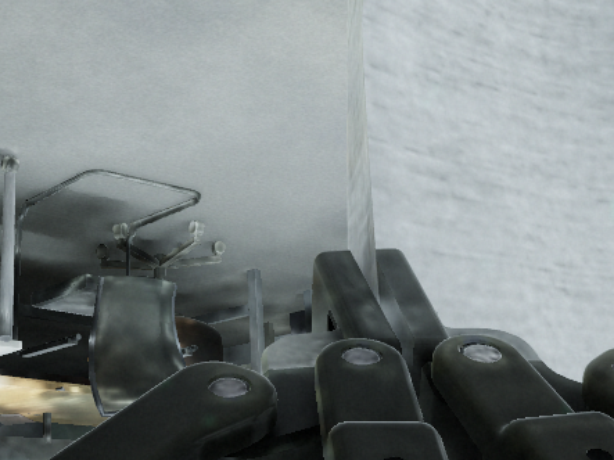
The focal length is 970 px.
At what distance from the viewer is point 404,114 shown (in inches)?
8.35

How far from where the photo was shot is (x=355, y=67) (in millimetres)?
180

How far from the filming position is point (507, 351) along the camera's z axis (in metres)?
0.132

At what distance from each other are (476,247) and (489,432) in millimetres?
100

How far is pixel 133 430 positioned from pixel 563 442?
1.86 inches

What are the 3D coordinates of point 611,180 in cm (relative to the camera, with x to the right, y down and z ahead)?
(7.5, -1.2, 25.0)

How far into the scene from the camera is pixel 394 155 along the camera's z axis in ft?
0.678

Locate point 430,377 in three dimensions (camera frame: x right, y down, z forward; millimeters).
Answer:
(17, 20, 137)

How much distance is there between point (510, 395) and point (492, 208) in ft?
0.336

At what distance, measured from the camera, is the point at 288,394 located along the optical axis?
0.132 meters

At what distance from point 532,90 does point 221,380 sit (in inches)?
5.82

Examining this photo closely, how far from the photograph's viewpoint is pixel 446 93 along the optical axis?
0.223m

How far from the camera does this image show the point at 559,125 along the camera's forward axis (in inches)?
9.71

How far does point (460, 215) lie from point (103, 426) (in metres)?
0.117

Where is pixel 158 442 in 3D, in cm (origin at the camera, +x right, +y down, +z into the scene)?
(-1.7, 2.4, 11.1)

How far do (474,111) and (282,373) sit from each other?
0.110m

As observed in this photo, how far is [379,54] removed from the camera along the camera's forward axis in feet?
0.692

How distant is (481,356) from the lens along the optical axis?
0.130m
